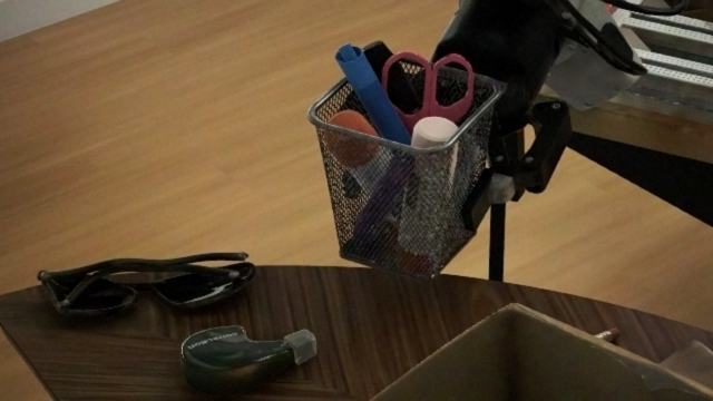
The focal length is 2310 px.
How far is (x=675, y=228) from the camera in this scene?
3300 mm

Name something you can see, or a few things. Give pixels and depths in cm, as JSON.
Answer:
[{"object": "mesh pen bin", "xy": [388, 246], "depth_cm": 148.4}, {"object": "blue marker", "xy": [369, 93], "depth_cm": 144.3}]

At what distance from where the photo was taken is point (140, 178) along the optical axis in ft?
11.159

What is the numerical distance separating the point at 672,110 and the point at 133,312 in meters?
0.668

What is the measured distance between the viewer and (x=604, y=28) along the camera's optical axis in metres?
1.552

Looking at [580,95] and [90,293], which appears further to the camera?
[580,95]

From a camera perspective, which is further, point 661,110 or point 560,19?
point 661,110

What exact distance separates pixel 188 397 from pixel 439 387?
0.199 metres

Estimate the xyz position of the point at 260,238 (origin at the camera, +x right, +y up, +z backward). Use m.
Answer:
(-0.136, -0.054, -3.264)

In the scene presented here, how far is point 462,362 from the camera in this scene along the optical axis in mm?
1285

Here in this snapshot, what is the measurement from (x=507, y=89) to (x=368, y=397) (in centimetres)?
23.5

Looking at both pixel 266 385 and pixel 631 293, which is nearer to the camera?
pixel 266 385

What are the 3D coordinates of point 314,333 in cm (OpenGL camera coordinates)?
(-2.6, -8.4, -145.9)

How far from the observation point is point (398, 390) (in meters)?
1.246

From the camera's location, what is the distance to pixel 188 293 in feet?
4.894

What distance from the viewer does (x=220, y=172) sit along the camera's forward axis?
3420 mm

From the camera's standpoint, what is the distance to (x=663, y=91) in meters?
1.994

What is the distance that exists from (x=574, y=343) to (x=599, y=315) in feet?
0.633
